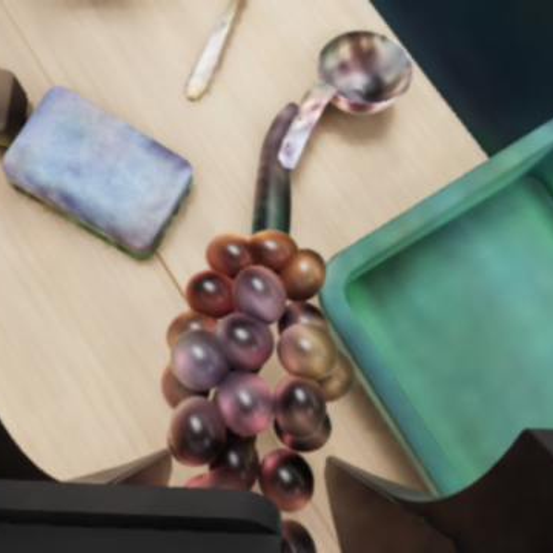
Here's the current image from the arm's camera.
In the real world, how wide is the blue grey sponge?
0.080 m

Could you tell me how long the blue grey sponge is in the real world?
0.116 m

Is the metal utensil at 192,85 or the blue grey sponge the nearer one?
the blue grey sponge

